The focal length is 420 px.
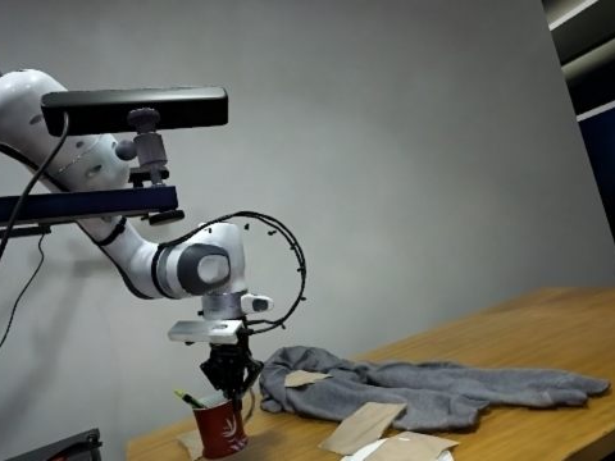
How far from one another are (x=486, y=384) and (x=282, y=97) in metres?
1.120

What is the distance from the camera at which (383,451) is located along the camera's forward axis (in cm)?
68.8

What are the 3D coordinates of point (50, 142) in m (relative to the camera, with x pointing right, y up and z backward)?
(-0.308, 0.105, -0.494)

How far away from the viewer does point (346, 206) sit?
154.2 cm

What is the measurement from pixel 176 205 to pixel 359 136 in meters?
1.296

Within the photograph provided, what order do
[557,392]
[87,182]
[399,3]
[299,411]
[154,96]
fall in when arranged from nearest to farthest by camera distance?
[154,96]
[87,182]
[557,392]
[299,411]
[399,3]

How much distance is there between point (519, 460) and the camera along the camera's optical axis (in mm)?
605

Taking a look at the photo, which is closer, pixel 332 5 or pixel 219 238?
pixel 219 238

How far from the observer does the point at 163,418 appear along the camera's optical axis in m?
1.203

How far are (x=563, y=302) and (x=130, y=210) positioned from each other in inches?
54.93

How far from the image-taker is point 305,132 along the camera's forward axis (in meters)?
1.522

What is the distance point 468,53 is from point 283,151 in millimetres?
1042

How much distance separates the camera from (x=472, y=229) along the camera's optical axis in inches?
69.07

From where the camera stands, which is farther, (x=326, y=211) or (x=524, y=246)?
(x=524, y=246)

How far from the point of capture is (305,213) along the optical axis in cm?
147.4

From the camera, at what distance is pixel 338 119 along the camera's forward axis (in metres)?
1.585

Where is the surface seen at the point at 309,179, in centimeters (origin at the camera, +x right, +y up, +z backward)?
(0.6, 18.1, -149.9)
